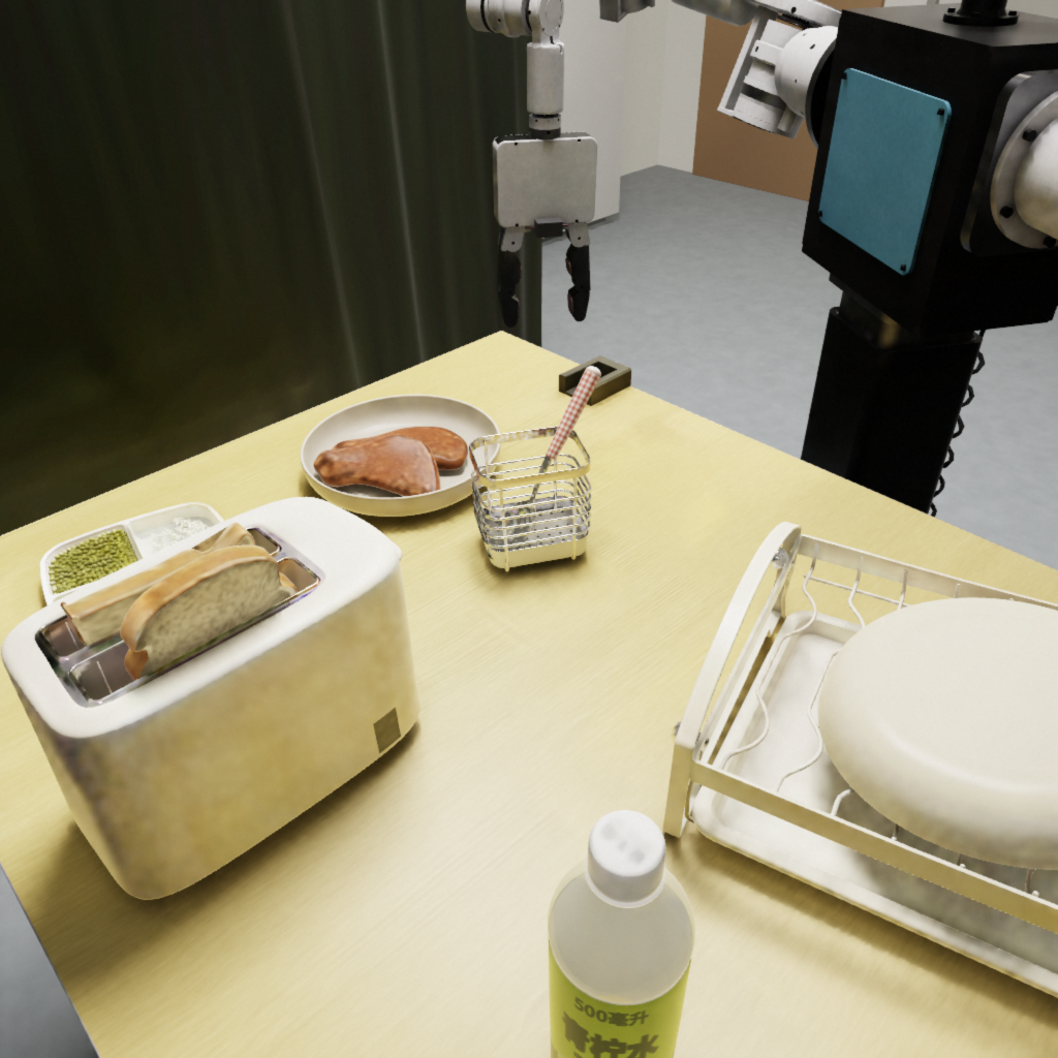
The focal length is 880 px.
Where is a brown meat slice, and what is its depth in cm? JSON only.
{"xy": [389, 467], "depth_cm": 90.1}
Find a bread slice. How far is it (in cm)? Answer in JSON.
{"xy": [208, 584], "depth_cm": 48.1}
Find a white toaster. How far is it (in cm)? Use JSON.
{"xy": [308, 729], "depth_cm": 56.0}
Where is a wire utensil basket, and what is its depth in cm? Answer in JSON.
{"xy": [567, 533], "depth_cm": 83.1}
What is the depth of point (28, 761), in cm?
64.6
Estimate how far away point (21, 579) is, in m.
0.816
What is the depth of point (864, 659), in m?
0.579
